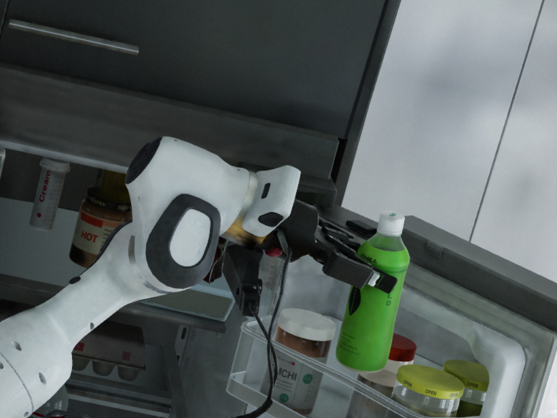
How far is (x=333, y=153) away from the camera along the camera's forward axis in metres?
3.555

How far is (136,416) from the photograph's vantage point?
4.342 m

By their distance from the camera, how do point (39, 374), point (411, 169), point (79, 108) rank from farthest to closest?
1. point (411, 169)
2. point (79, 108)
3. point (39, 374)

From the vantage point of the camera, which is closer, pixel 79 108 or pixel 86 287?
pixel 86 287

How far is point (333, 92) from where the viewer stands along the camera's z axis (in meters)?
3.570

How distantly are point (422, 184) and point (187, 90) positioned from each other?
62.7 cm

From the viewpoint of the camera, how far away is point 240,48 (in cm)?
353.4

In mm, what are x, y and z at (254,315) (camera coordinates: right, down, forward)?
(-29, 125, 3119)

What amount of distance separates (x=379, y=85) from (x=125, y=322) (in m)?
0.626

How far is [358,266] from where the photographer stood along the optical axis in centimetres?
317.6

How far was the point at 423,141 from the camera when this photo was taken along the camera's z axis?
13.225ft

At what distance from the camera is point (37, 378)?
300.5 centimetres

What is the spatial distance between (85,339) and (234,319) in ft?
0.968

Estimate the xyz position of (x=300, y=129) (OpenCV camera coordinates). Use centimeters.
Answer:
(3.0, -10.7, 356.0)

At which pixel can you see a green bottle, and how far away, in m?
(372, 313), 3.239 m

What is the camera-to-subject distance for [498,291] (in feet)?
10.876

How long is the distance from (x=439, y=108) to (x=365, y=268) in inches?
34.44

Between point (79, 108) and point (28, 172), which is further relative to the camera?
point (28, 172)
